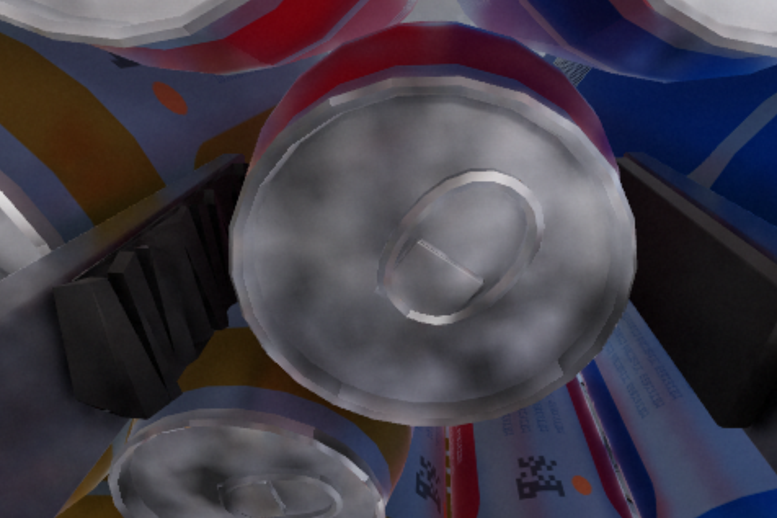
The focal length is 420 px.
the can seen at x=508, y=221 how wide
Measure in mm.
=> 51 millimetres
